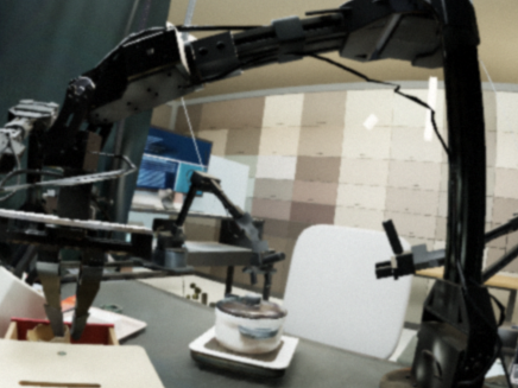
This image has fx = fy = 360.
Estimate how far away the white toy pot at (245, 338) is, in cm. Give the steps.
Actual span ≈ 10.2 cm
Edge pixels: (215, 328), (281, 336)
Span in pixels = √((281 − 215)² + (336 − 328)²) = 66 px
Distance from the camera = focal length × actual span / span in pixels = 360 × 10.2 / 66 = 55.6 cm
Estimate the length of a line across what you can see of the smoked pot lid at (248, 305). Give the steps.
Actual span ≈ 11.5 cm
Edge pixels: (216, 302), (286, 309)
Span in pixels = √((286 − 216)² + (309 − 302)²) = 70 px
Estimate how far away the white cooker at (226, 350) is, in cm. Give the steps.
Actual span ≈ 15.5 cm
Edge pixels: (189, 346), (291, 359)
Span in pixels = √((291 − 189)² + (359 − 346)²) = 103 px
Distance from the camera = focal length × actual span / span in pixels = 360 × 15.5 / 103 = 54.2 cm
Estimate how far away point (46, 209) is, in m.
0.806
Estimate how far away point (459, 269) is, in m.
0.266
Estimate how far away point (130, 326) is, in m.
0.631
